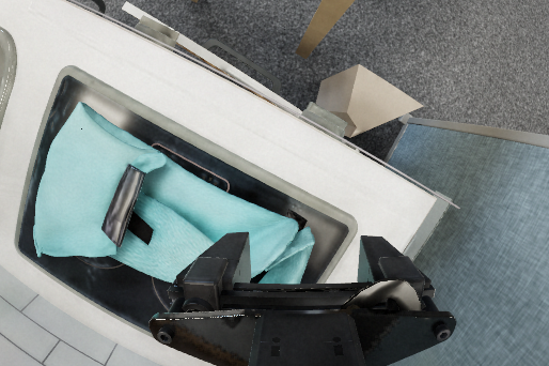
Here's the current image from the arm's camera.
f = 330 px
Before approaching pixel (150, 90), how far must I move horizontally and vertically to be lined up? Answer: The move is 112 millimeters left and 85 millimeters up.
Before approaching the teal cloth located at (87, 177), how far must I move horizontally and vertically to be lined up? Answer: The move is 155 millimeters left and 24 millimeters up.
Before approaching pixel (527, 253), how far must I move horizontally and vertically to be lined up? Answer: The move is 252 millimeters right and 78 millimeters down.
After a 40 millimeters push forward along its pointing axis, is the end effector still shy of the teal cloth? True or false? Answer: True
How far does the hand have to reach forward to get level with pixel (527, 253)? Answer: Pixel (527, 253): 124 millimeters.
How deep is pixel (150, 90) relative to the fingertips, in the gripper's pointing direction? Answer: Approximately 87 millimeters.
